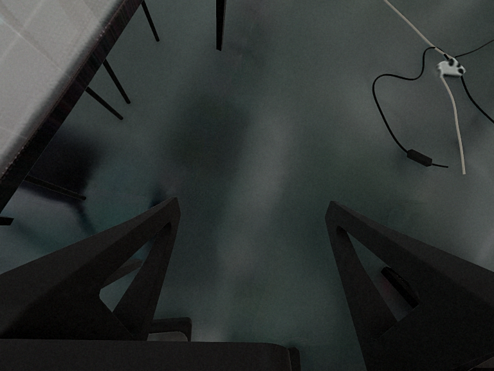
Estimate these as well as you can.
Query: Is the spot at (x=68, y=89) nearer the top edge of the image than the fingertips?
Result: Yes.
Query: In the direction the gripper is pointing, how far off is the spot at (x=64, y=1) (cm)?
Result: 7.6 cm in the pointing direction.
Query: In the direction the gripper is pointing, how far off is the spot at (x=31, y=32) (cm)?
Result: 5.5 cm in the pointing direction.
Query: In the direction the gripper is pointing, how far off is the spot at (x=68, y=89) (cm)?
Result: 3.6 cm in the pointing direction.
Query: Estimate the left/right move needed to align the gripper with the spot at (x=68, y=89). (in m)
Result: Close to 0.109 m left.
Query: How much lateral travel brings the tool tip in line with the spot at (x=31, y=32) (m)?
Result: That's 0.130 m left.
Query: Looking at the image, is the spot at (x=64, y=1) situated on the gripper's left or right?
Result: I'd say left.
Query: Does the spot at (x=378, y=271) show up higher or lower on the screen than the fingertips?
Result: The spot at (x=378, y=271) is lower in the photo.
